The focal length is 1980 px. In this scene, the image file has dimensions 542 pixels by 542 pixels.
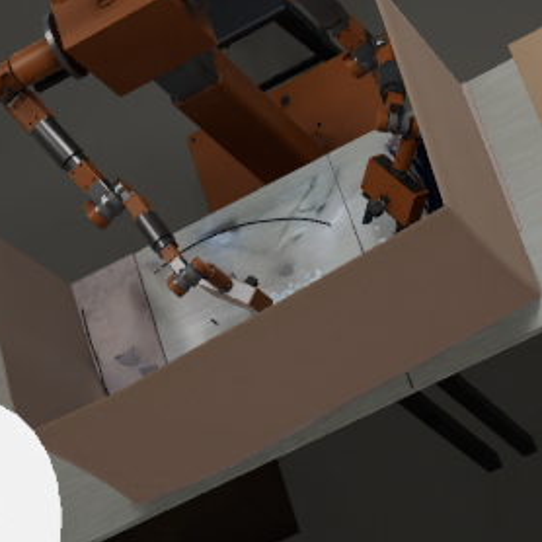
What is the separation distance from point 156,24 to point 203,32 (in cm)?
12.7

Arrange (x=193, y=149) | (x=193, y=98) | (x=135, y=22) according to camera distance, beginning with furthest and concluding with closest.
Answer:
(x=193, y=149) > (x=193, y=98) > (x=135, y=22)

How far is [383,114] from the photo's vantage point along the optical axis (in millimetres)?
4318

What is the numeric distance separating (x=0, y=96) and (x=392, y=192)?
94.4cm

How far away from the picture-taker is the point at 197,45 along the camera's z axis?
4571 millimetres

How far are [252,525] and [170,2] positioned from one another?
1456mm

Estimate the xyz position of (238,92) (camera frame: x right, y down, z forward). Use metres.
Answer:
(-0.078, -0.434, 4.829)

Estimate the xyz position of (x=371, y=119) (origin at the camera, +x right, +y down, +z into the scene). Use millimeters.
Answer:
(268, -403, 5296)

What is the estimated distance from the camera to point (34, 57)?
4.546 meters

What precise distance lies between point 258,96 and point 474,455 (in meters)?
1.049

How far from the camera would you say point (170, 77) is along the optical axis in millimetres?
4684

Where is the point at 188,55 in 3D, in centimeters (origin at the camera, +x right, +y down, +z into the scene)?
(-19.2, -49.9, 459.3)

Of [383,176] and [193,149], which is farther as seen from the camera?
[193,149]

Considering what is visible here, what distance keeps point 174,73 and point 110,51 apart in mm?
228

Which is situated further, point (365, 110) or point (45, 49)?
point (365, 110)

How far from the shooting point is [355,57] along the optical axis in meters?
4.561

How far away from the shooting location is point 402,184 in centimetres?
439.4

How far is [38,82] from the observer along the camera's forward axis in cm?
461.9

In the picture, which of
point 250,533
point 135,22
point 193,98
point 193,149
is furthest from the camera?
point 193,149

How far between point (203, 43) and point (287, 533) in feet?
4.603

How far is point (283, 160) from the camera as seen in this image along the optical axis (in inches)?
201.76

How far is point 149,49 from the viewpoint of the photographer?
4.531 m

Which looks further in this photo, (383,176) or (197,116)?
(197,116)
